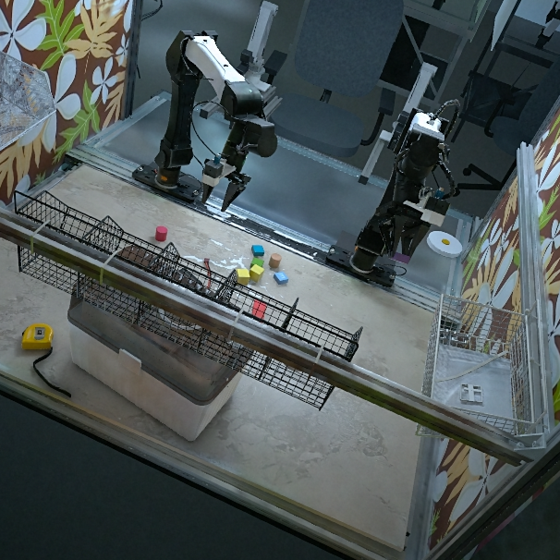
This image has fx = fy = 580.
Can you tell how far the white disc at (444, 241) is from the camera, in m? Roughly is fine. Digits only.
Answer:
1.8
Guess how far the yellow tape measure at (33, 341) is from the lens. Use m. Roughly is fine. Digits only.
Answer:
1.2
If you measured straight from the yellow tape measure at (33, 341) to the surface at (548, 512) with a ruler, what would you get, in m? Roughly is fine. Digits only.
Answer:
1.0
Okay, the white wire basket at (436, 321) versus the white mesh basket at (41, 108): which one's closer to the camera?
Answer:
white wire basket
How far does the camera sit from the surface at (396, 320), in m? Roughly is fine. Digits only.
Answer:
1.5
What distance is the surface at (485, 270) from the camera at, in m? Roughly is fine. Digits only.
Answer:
1.5
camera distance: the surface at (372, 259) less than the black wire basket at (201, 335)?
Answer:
No.
